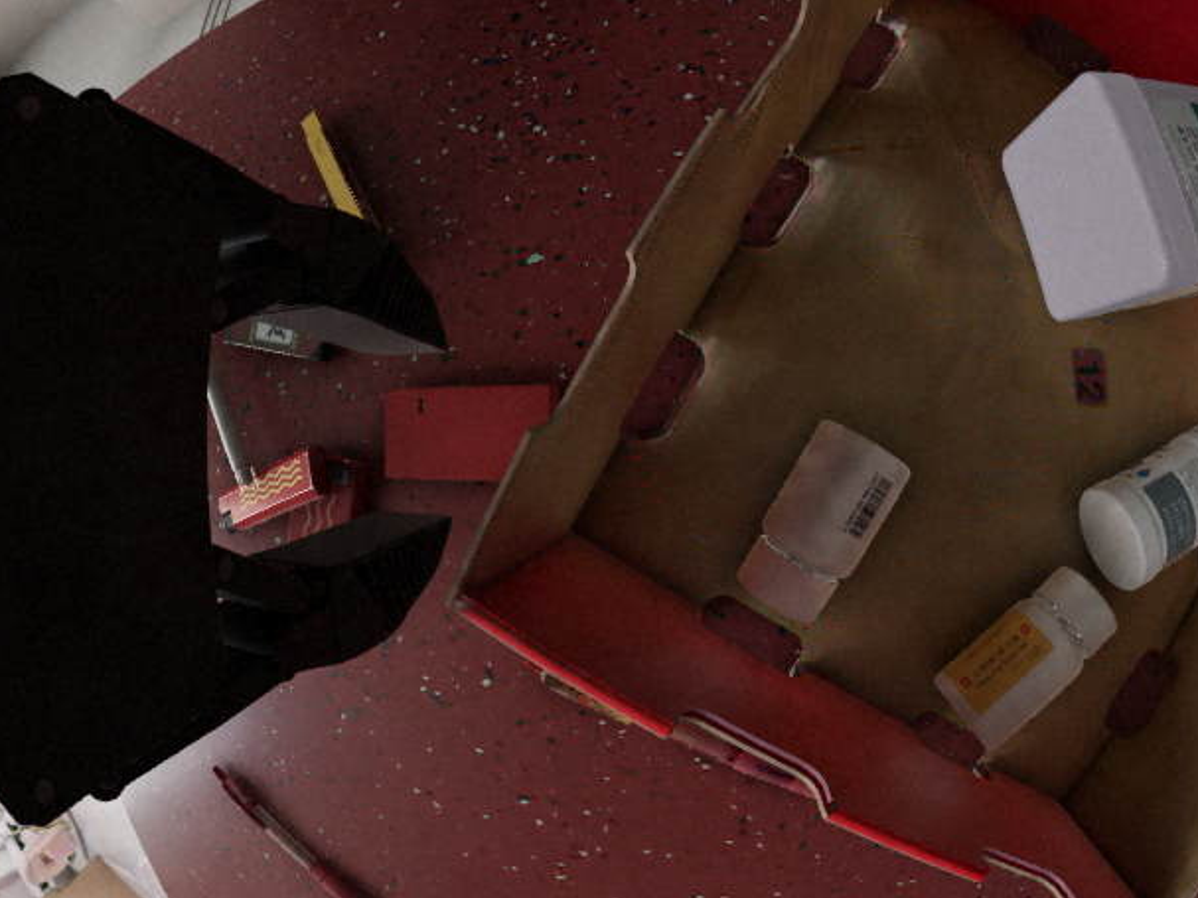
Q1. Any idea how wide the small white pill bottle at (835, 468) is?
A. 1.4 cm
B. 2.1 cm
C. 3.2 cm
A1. C. 3.2 cm

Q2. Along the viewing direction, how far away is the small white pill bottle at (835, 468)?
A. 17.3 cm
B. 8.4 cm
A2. A. 17.3 cm

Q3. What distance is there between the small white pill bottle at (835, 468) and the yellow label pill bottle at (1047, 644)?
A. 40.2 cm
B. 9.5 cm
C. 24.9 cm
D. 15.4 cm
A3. B. 9.5 cm

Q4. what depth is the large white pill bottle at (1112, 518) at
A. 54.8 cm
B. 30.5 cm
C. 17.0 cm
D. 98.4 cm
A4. C. 17.0 cm

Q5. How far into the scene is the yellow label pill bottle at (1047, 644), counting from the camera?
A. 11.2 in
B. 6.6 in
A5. B. 6.6 in

